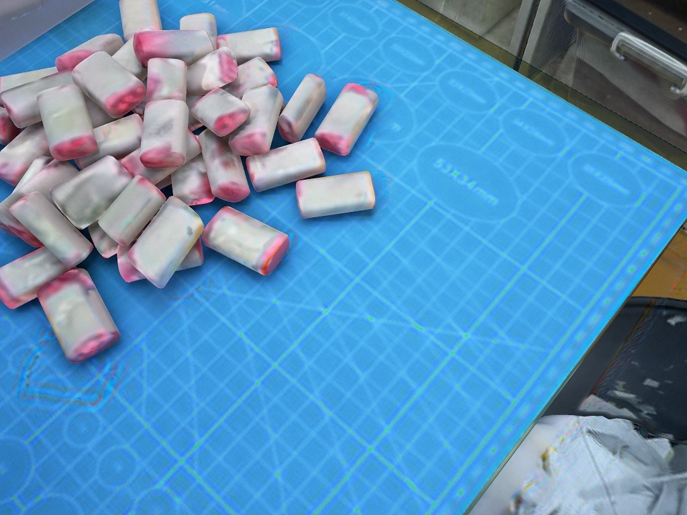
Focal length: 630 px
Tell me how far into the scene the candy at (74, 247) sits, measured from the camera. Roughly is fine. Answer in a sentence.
Seen from the camera, the candy at (74, 247) lies at a depth of 25 centimeters.
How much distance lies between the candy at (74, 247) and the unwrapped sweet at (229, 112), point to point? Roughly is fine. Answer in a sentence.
The direct distance between the candy at (74, 247) and the unwrapped sweet at (229, 112) works out to 9 centimeters.
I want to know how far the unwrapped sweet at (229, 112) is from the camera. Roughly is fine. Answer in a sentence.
The unwrapped sweet at (229, 112) appears at a camera distance of 27 centimeters.
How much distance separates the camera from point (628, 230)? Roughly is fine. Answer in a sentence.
Measured from the camera, point (628, 230) is 27 centimeters away.
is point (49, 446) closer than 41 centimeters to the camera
Yes
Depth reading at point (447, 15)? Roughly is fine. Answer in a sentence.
Measured from the camera, point (447, 15) is 128 centimeters away.
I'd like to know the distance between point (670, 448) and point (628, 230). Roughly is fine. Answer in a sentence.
The actual distance between point (670, 448) and point (628, 230) is close to 51 centimeters.
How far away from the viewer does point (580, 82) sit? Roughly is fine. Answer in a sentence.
Point (580, 82) is at a depth of 111 centimeters.
